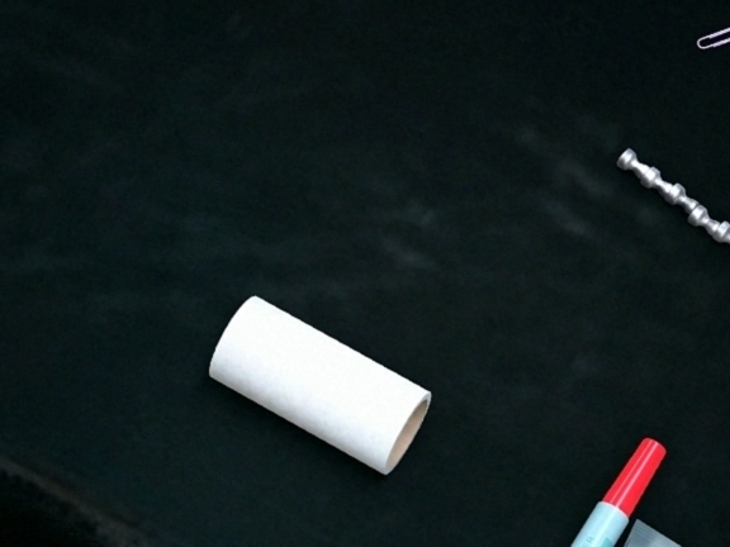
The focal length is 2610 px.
[request] Work out how far the white roll at (363, 419) is from the camera's viewpoint.
Options: 1.92 m | 2.95 m | 4.52 m | 1.25 m
[reply] 1.25 m
[request] How much distance lies between the white roll at (363, 419) and the marker at (614, 522), point to point?
Options: 0.13 m | 0.08 m | 0.05 m | 0.22 m
[reply] 0.13 m
[request] How far does the marker at (614, 522) lie from the point of view of this shot?
Options: 2.54 m | 5.13 m | 1.26 m
[reply] 1.26 m
[request] How far from the point at (280, 407) is the point at (349, 361)?
Options: 0.07 m | 0.13 m | 0.04 m | 0.24 m
[reply] 0.04 m
[request] how far away is the point at (280, 407) from the camera in this shot
Options: 0.64 m | 1.27 m | 0.17 m | 0.33 m
[reply] 1.27 m
[request] Please report the distance between the lens and the point at (356, 441).
Options: 2.46 m | 1.26 m
[reply] 1.26 m
[request] Judge whether the point at (318, 431) lies more than 2 m away from the camera.
Options: Yes | No
[reply] No
